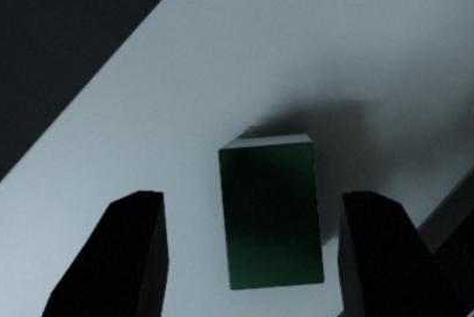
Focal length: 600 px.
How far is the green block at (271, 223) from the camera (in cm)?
16.0
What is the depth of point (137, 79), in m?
0.198
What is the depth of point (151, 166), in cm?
19.8
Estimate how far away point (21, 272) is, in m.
0.200
